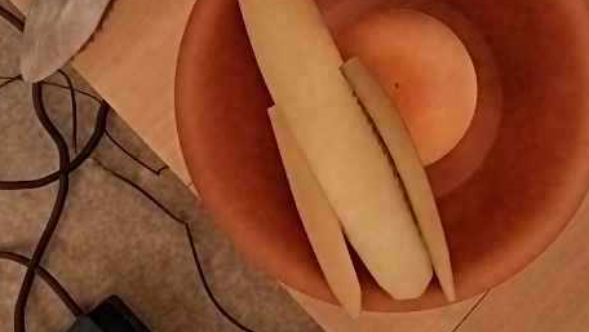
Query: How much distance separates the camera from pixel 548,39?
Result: 14.8 cm
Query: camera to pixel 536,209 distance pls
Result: 14.5 cm
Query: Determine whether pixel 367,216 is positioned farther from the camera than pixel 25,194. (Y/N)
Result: N
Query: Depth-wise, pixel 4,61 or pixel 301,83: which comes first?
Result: Pixel 301,83
